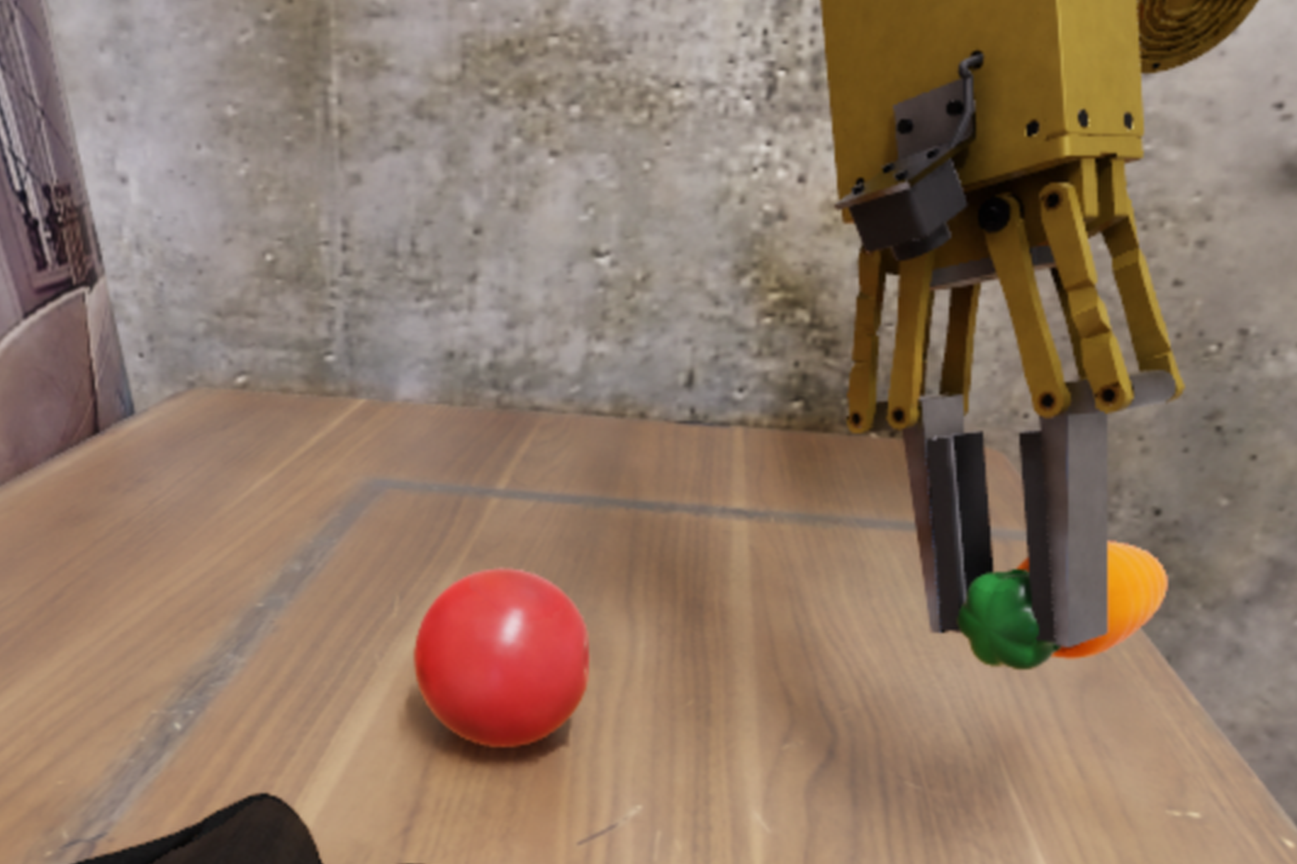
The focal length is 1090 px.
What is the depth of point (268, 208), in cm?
97.3
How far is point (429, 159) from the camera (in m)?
0.930
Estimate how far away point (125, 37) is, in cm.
94.1
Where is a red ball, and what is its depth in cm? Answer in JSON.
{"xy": [526, 670], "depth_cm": 44.0}
